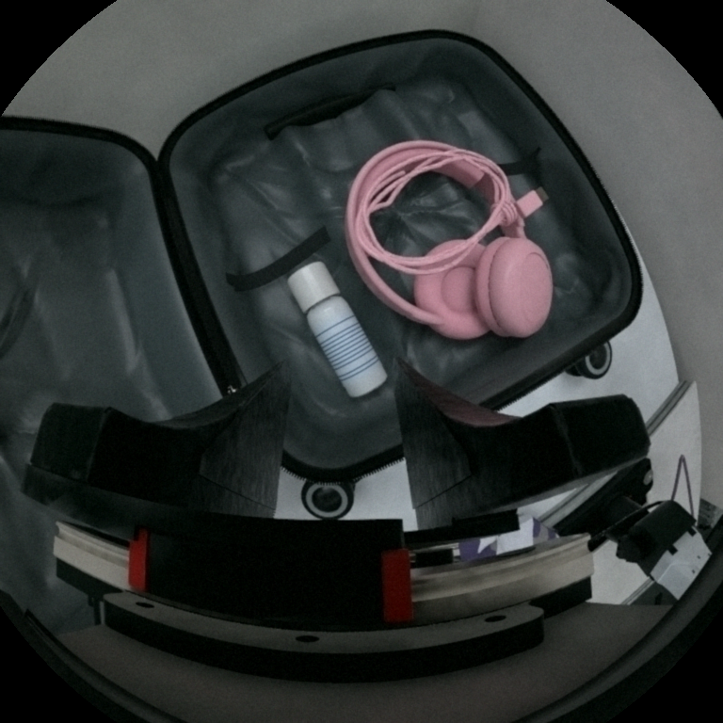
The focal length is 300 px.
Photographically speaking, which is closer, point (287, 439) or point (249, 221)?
point (287, 439)

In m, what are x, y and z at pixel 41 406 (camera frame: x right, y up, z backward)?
(-0.262, -0.037, -0.144)

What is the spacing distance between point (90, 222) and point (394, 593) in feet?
1.337

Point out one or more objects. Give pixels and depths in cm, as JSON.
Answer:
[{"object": "white bottle", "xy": [339, 321], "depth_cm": 26.2}, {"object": "pink headphones", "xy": [457, 281], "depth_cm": 25.5}]

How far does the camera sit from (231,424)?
7.4cm

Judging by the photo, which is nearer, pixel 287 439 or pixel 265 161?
pixel 287 439

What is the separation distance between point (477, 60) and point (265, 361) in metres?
0.434

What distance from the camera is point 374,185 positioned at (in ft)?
0.738

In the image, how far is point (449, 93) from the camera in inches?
11.20

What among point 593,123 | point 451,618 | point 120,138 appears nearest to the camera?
point 451,618

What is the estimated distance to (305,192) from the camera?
0.953 feet

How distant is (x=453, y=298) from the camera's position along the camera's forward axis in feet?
0.851

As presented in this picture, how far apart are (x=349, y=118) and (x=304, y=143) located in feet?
0.244

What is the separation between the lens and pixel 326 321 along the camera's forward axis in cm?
26.2

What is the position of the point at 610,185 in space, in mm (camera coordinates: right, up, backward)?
(407, 287, -311)

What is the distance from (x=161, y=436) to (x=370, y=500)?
13.08 inches

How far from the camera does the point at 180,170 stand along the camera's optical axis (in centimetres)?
22.7

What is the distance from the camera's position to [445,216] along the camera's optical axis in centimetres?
27.8
